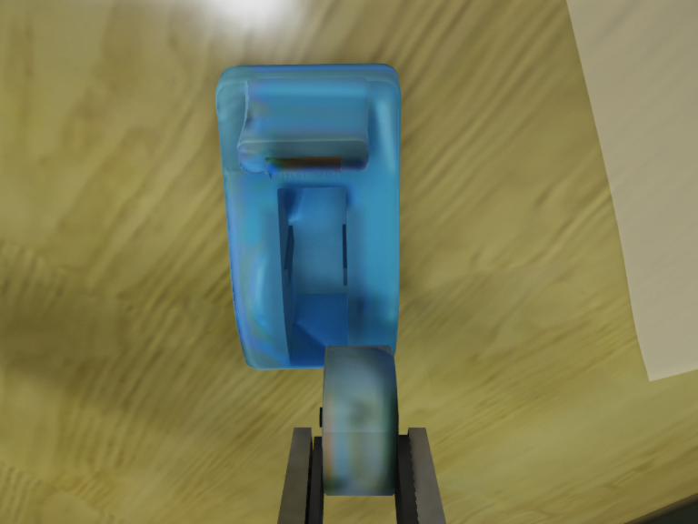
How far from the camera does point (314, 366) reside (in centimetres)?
17.5

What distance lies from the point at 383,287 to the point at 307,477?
6.6cm

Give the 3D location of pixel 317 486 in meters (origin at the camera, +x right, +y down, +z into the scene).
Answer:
(-0.007, 0.047, 0.105)

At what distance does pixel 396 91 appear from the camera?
0.464 feet

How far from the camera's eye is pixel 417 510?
0.331 feet

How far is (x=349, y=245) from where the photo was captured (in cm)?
15.3

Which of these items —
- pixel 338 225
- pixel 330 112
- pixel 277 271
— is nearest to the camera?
pixel 330 112

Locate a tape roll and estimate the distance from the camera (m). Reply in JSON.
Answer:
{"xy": [349, 418], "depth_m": 0.112}

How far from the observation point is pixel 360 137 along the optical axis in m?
0.12

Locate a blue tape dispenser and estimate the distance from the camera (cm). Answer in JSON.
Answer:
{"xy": [326, 184], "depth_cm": 14.8}

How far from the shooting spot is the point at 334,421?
0.367 feet

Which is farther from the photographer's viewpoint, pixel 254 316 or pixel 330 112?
pixel 254 316

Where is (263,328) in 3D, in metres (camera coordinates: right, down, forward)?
(-0.028, 0.022, 0.162)

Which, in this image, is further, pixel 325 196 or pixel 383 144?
pixel 325 196

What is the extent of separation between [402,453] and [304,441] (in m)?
0.02

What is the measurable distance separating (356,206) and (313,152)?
0.03m

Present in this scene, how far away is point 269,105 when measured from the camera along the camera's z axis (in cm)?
13.1

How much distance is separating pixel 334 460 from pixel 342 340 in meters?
0.07

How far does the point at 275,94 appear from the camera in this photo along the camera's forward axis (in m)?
0.14
